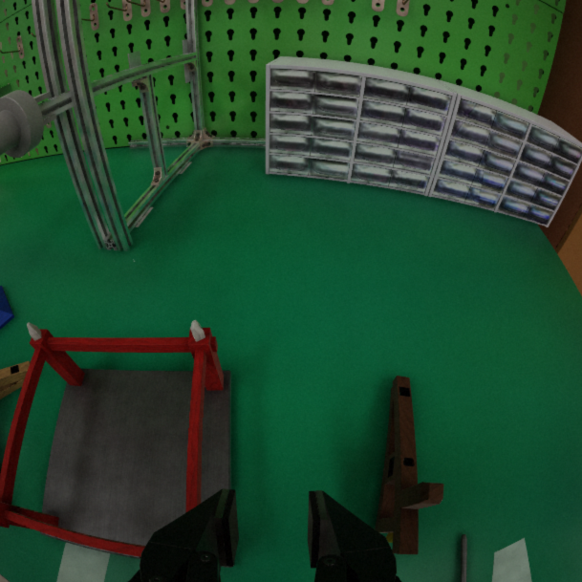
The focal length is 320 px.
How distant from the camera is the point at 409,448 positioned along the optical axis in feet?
0.721

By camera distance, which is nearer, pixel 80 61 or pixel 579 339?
pixel 80 61

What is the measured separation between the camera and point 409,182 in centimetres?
56.7

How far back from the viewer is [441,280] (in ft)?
1.368

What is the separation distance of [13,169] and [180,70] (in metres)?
0.689

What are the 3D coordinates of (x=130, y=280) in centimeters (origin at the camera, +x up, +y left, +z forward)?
(1.5, 21.7, 39.2)

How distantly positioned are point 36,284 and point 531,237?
91.3 centimetres

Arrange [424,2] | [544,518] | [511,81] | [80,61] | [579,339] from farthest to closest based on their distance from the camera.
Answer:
[511,81] > [424,2] > [579,339] > [80,61] > [544,518]

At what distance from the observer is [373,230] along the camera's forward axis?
486 millimetres

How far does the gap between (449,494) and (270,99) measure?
612 millimetres

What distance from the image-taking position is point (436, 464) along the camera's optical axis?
0.811ft

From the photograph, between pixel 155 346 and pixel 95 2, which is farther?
pixel 95 2

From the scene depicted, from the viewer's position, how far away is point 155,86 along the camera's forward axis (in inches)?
23.83

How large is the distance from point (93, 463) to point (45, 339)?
12.1 centimetres

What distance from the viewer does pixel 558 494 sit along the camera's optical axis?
0.205 metres

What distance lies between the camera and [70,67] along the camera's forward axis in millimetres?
230

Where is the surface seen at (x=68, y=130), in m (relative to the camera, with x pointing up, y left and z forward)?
(0.200, 0.275, 0.289)

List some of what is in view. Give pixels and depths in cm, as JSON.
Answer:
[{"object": "metal stand", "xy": [10, 126], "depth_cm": 17.7}, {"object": "open frame structure", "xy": [169, 436], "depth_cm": 25.0}]
